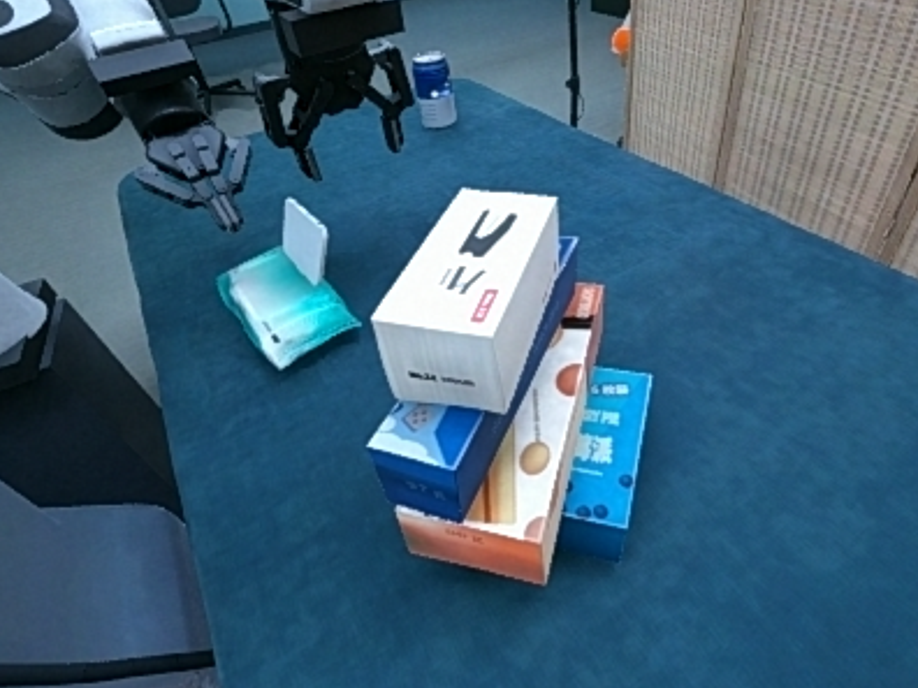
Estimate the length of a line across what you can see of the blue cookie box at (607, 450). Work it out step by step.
True size: about 14.3 cm
Edges: (587, 555), (623, 370)
Apparent size = sqrt((623 - 587)^2 + (555 - 370)^2) = 188 px
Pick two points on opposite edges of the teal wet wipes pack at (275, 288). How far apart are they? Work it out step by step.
True size: about 11.4 cm
Edges: (234, 312), (324, 261)
Apparent size = sqrt((324 - 234)^2 + (312 - 261)^2) = 103 px
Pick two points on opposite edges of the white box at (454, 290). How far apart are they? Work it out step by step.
True size: about 8.1 cm
Edges: (403, 271), (539, 321)
Apparent size = sqrt((539 - 403)^2 + (321 - 271)^2) = 145 px
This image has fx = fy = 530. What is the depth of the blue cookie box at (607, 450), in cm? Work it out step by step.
Distance from the camera = focal length * true size / apparent size = 530 * 14.3 / 188 = 40.3 cm
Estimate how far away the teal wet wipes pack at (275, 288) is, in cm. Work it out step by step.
Distance from the camera = focal length * true size / apparent size = 530 * 11.4 / 103 = 58.7 cm
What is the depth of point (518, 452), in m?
0.32
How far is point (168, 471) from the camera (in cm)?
75.1
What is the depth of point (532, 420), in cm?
33.7
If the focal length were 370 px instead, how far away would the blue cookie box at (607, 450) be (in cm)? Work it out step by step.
Distance from the camera = focal length * true size / apparent size = 370 * 14.3 / 188 = 28.1 cm
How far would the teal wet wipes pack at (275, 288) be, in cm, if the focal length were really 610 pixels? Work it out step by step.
Distance from the camera = focal length * true size / apparent size = 610 * 11.4 / 103 = 67.5 cm
